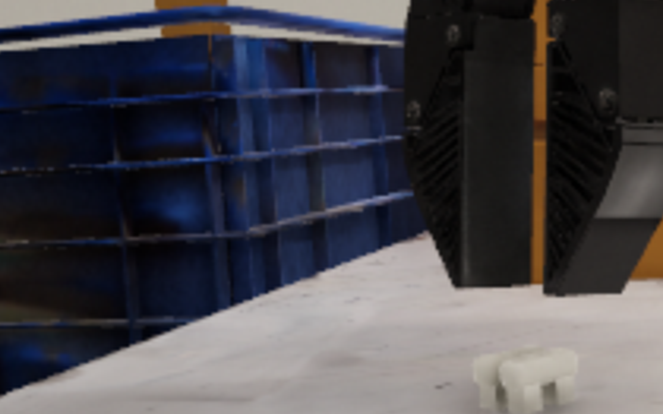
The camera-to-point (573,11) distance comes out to 14.1 in.
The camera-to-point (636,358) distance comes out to 17.4 in.
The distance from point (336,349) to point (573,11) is 7.3 in.
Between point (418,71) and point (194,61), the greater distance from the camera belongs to point (194,61).
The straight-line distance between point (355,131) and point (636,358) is 23.6 in.
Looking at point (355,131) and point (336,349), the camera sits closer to point (336,349).
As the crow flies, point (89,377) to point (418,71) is 6.4 in.
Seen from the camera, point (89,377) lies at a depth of 19.4 in.
